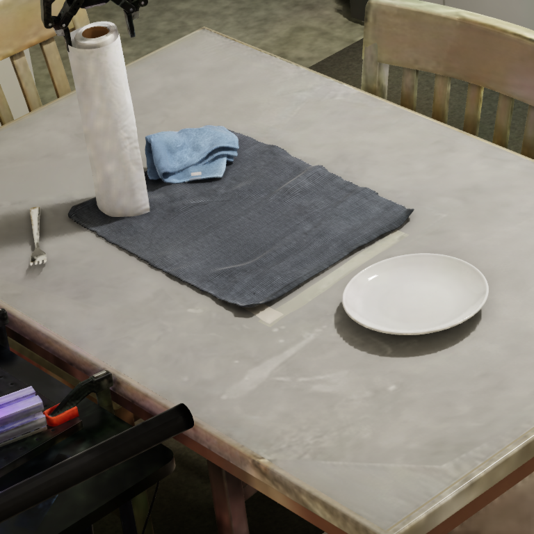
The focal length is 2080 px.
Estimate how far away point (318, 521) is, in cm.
260.2
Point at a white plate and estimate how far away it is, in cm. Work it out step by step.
Pixel: (450, 297)
Opposite edges: (342, 299), (488, 289)
Apparent span = sqrt((488 - 342)**2 + (299 - 289)**2) = 146 px
True span ~ 19.7 cm
Depth = focal length * true span / apparent span = 2080 * 19.7 / 146 = 280.7 cm
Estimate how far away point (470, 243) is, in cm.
294.1
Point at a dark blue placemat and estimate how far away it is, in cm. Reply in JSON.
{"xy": [271, 192], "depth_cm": 311.2}
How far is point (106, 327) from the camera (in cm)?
286.3
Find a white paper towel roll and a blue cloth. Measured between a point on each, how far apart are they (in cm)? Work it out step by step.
White paper towel roll: at (99, 81), depth ~ 297.9 cm
Blue cloth: at (175, 163), depth ~ 316.8 cm
Difference in the image plane ~ 14.8 cm
Depth difference = 316.8 - 297.9 = 18.9 cm
Straight-line distance = sqrt(difference in the image plane**2 + depth difference**2) = sqrt(14.8**2 + 18.9**2) = 24.0 cm
